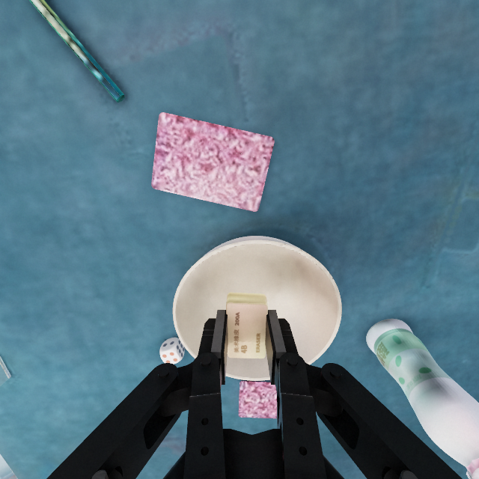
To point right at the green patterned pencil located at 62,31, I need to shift 0.115 metres left and 0.174 metres up.
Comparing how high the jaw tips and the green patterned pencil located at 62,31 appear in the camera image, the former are lower.
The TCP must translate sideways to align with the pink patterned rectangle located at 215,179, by 0.023 metres left.
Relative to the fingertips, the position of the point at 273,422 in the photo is lower.
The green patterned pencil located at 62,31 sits 0.156 metres from the camera.
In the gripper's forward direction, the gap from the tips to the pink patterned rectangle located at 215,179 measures 0.070 metres.
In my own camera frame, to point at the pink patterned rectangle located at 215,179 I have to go up.
